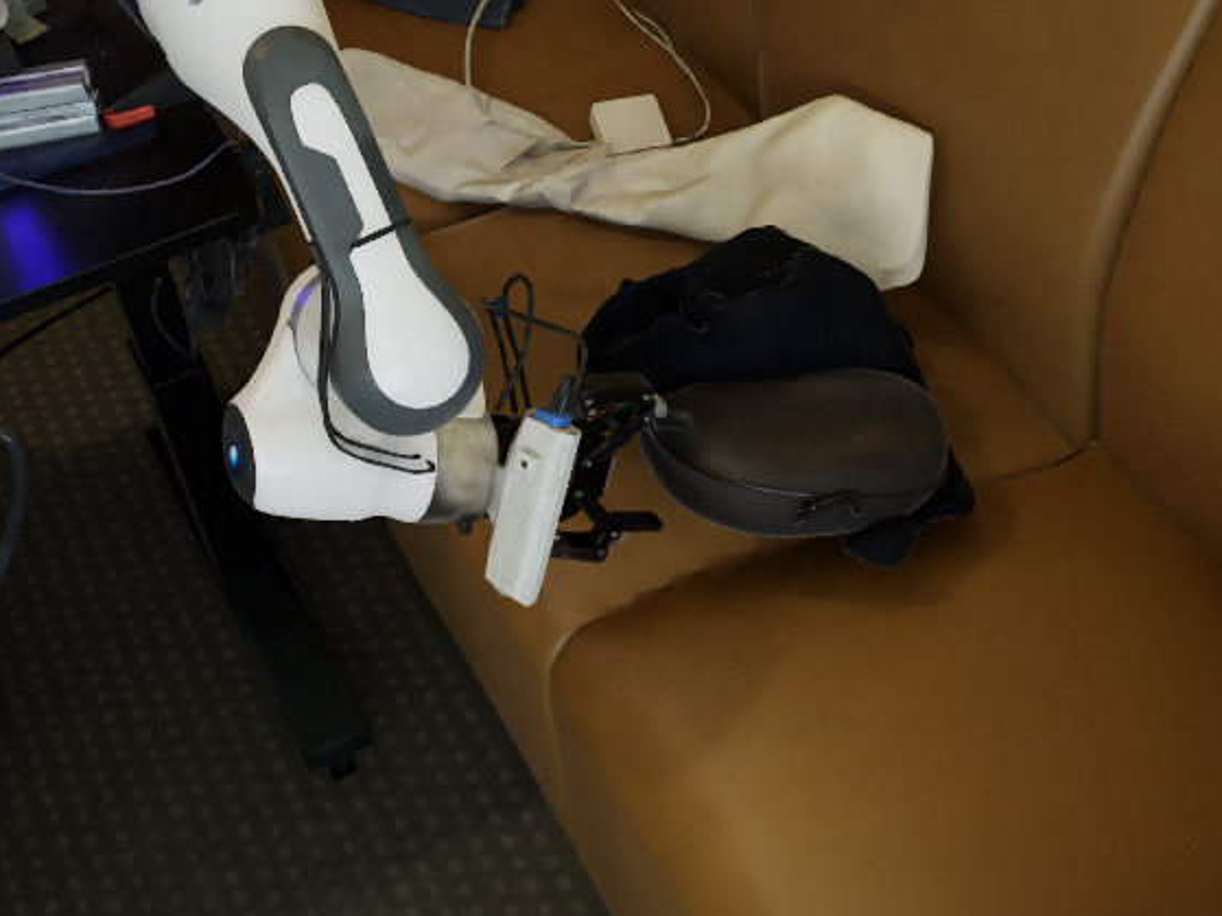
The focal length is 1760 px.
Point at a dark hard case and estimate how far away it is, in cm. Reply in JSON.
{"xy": [884, 433], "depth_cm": 136.0}
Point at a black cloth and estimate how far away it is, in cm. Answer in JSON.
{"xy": [759, 289], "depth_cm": 143.5}
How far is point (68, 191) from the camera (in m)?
1.349
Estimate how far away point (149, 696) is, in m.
1.953
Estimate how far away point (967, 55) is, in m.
1.478
